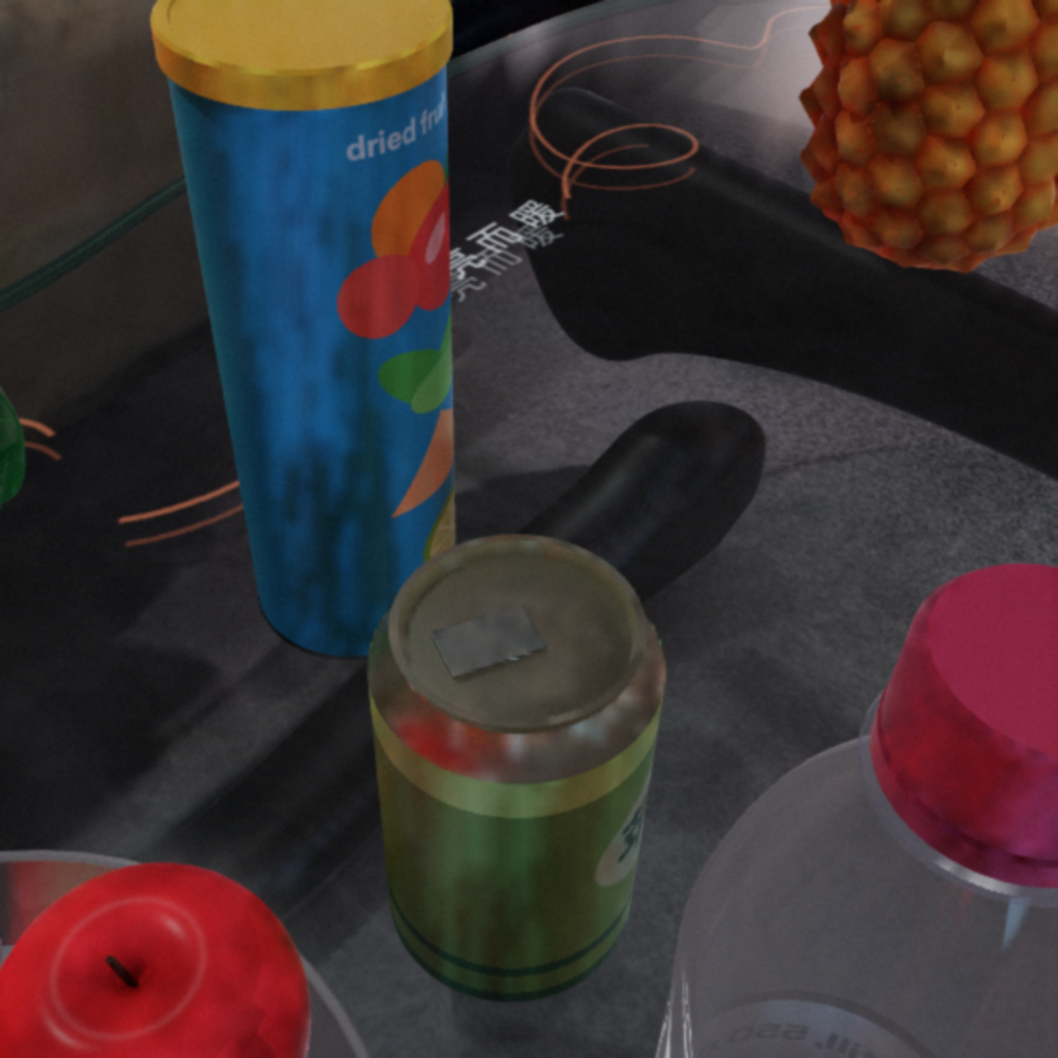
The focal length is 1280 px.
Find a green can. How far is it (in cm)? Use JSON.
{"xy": [528, 698], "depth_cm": 26.7}
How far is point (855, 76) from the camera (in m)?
0.399
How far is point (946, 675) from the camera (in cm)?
13.0
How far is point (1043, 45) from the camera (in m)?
0.372
